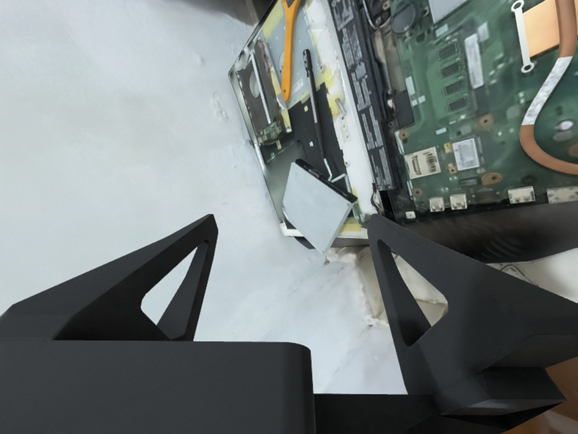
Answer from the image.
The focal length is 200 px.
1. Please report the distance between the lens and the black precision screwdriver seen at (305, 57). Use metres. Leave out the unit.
0.264
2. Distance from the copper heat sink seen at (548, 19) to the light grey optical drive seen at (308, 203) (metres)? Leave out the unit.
0.273
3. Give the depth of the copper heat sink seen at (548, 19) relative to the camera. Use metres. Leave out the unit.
0.134
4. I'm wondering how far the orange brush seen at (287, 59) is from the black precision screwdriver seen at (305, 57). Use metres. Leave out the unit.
0.039
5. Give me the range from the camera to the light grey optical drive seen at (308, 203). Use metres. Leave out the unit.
0.345
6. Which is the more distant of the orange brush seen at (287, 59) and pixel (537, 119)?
orange brush seen at (287, 59)
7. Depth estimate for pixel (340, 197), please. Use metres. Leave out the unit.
0.291
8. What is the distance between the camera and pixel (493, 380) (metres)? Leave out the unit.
0.052
